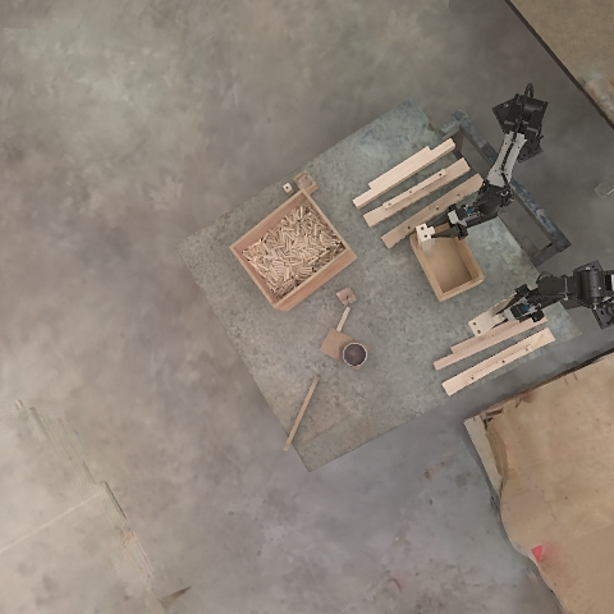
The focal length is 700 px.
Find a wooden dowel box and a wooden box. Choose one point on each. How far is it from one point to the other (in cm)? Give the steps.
Wooden dowel box: pixel (329, 274), depth ≈ 238.4 cm
Wooden box: pixel (449, 262), depth ≈ 235.9 cm
Gap in the image plane ≈ 40.4 cm
Depth gap = 238.4 - 235.9 = 2.5 cm
Distance = √(gap in the image plane² + depth gap²) = √(40.4² + 2.5²) = 40.5 cm
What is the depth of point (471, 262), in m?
2.165
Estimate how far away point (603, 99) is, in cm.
231.7
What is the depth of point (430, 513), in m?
3.071
